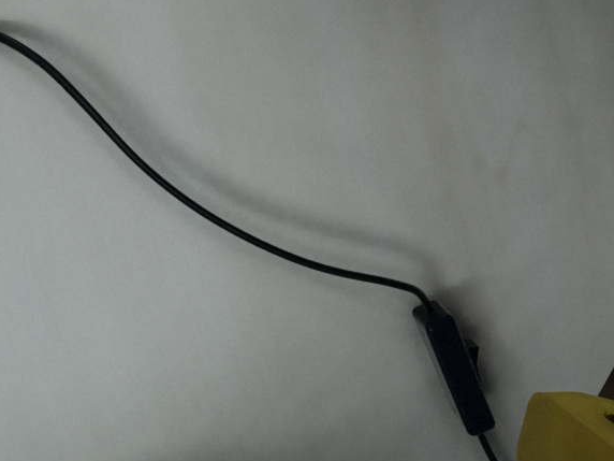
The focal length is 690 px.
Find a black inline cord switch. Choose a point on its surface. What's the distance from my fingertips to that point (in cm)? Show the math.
Where the fingertips would meet: at (236, 432), depth: about 9.5 cm
Black inline cord switch: at (450, 353), depth: about 30.4 cm
Forward = object depth - fingertip depth = 30.4 - 9.5 = 20.9 cm
Right of the fingertips: about 9.9 cm
Down from the fingertips: about 2.4 cm
Straight-line distance = sqrt(forward^2 + right^2 + down^2) = sqrt(20.9^2 + 9.9^2 + 2.4^2) = 23.3 cm
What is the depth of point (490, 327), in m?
0.328
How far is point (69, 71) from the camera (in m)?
0.299
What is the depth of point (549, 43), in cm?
29.8
